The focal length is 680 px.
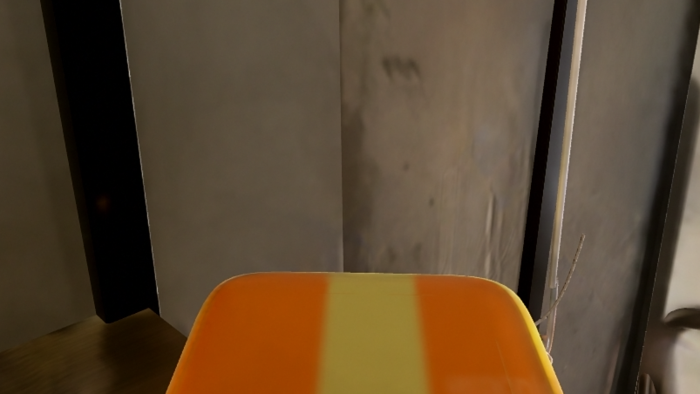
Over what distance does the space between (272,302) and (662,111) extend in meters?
0.769

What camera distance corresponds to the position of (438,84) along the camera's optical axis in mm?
513

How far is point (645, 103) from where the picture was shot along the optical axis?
777mm

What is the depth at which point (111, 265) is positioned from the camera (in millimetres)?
342

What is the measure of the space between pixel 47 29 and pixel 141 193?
8.8 cm

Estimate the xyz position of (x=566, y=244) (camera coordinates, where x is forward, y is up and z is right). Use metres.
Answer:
(0.748, -0.052, 0.236)

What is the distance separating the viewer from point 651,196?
87.6 centimetres

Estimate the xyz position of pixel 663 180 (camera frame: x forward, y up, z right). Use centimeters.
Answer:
(88.9, 2.1, 40.6)

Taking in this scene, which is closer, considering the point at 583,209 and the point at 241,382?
the point at 241,382

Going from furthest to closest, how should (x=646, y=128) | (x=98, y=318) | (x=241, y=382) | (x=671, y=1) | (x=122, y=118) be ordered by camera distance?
1. (x=646, y=128)
2. (x=671, y=1)
3. (x=98, y=318)
4. (x=122, y=118)
5. (x=241, y=382)

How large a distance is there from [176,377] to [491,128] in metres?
0.471

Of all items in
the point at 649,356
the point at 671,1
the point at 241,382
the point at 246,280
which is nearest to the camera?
the point at 241,382

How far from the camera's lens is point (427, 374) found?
0.469 feet

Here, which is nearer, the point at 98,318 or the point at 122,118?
the point at 122,118

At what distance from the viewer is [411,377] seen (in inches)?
5.60

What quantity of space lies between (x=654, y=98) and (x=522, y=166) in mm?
259

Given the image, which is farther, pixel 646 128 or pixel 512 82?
pixel 646 128

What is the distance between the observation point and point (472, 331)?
15.7 centimetres

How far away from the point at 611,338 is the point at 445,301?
0.853 m

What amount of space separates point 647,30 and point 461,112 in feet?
1.008

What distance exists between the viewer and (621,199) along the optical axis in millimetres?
812

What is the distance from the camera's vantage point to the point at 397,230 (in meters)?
0.534

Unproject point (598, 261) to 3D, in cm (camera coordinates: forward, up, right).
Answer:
(82.3, -7.7, 29.8)
